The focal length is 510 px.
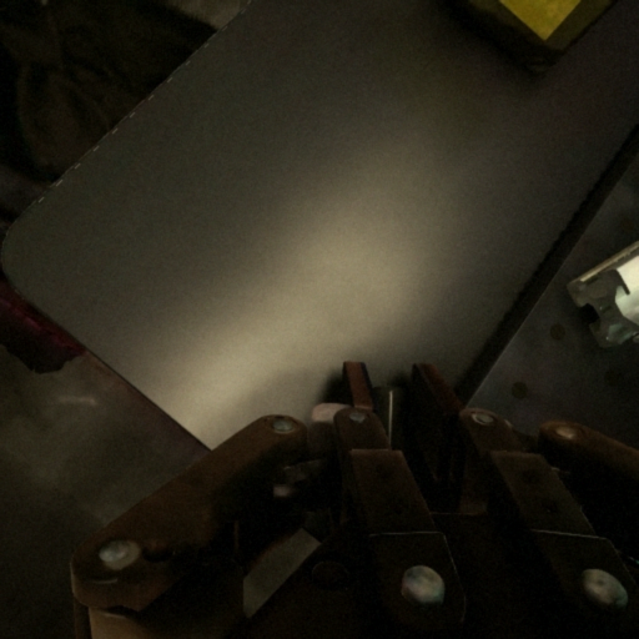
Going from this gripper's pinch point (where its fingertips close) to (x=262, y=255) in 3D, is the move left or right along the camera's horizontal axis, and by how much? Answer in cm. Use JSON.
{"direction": "left", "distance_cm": 4.3}

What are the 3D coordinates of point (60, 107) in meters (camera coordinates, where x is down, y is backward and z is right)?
(-0.386, -0.924, -0.473)

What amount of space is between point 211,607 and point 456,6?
0.232 m

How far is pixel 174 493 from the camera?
0.310 ft

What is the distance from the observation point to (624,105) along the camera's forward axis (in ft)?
0.713

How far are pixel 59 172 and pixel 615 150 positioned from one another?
93.5 centimetres

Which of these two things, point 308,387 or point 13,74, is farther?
point 13,74

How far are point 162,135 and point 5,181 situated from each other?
88.7cm

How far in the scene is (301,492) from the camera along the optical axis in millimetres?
123

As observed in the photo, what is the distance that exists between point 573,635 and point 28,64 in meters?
1.147

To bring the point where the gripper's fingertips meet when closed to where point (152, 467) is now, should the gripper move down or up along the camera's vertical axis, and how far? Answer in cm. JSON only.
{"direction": "down", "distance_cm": 25.3}

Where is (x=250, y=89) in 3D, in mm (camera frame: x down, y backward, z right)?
(-87, -191, -26)

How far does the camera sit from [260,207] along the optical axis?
18.5cm

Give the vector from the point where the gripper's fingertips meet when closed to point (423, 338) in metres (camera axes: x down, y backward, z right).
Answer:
(-0.017, -0.014, 0.016)

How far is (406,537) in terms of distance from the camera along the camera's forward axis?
78mm

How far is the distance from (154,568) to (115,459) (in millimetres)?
960

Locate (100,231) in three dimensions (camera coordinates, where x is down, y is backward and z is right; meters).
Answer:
(-0.030, -0.174, -0.075)

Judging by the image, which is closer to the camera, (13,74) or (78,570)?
(78,570)

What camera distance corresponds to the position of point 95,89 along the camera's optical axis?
938mm

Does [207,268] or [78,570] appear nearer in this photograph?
[78,570]

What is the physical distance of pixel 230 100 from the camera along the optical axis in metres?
0.189

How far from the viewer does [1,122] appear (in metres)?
0.906

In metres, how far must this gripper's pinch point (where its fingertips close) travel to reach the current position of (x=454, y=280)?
0.052

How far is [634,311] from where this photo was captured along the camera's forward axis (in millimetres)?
161

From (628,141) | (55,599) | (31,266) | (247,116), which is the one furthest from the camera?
(55,599)

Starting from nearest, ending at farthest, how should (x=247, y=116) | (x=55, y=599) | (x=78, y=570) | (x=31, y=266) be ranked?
(x=78, y=570), (x=31, y=266), (x=247, y=116), (x=55, y=599)

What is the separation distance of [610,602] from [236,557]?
68 millimetres
